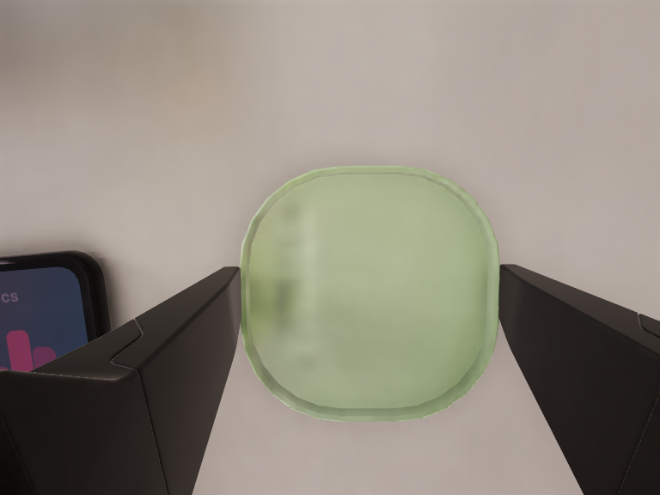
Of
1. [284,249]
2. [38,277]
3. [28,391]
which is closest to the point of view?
[28,391]

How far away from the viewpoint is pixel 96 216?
15.2cm

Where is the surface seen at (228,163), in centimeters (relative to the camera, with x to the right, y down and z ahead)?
(-3.5, -2.9, 15.0)

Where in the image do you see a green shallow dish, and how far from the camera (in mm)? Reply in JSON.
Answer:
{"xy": [369, 345], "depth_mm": 115}

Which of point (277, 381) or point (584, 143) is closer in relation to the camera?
point (277, 381)

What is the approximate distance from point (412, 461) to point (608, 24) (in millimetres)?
166

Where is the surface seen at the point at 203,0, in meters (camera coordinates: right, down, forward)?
(-0.042, -0.083, 0.145)

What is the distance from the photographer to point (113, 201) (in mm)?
152

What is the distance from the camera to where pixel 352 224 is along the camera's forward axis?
11.2 centimetres

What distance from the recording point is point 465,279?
113 mm

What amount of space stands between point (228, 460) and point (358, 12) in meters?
0.17

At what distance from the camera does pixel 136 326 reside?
74mm

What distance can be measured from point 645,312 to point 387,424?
0.10 m

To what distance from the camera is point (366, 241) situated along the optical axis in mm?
113

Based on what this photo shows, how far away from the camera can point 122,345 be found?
0.07 meters

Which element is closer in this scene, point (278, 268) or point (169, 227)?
point (278, 268)

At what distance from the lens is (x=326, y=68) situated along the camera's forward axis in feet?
0.48

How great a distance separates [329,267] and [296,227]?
14 mm
